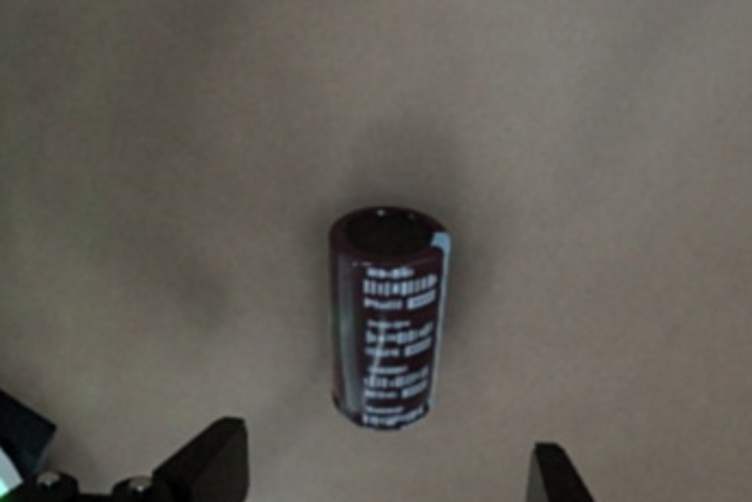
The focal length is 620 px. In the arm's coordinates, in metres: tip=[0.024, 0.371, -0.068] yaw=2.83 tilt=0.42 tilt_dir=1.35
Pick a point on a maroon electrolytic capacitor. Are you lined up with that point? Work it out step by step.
Maroon electrolytic capacitor: at (392, 346)
Spot straight below the gripper: (393, 407)
Gap right in the picture ≈ 0.000 m
Gap up in the picture ≈ 0.023 m
Picture right, in the arm's axes = (cos(yaw), sin(yaw)) = (cos(2.83), sin(2.83)) = (-0.952, 0.307)
Picture up, in the arm's axes = (-sin(yaw), cos(yaw)) = (-0.307, -0.952)
Move = gap right × picture right + gap up × picture up = 0.000 × (-0.952, 0.307) + 0.023 × (-0.307, -0.952) = (-0.007, -0.022) m
Target = tip + move = (0.024, 0.371) + (-0.007, -0.022) = (0.017, 0.349) m
Length of the move = √((-0.007)² + (-0.022)²) = 0.023 m
Lined up (within 0.02 m)? 0.023 ≥ 0.02, so no
